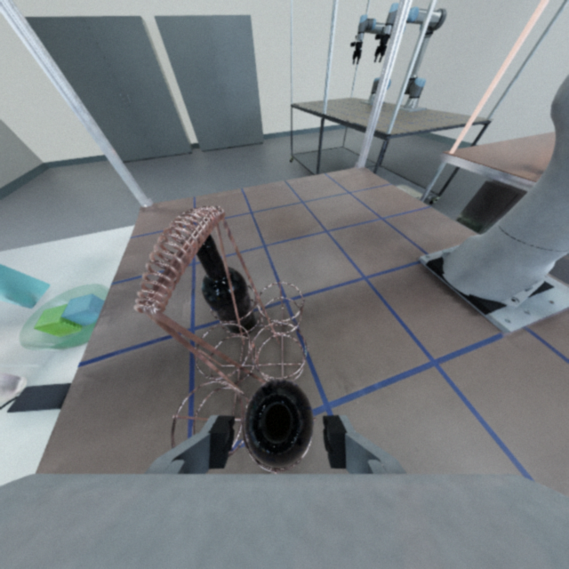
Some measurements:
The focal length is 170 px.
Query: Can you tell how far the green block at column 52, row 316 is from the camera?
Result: 18.0 in
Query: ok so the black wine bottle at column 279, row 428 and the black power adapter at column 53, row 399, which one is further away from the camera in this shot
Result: The black power adapter
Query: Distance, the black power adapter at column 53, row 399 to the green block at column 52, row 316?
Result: 8.8 in
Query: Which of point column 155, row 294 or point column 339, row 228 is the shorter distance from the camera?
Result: Point column 155, row 294
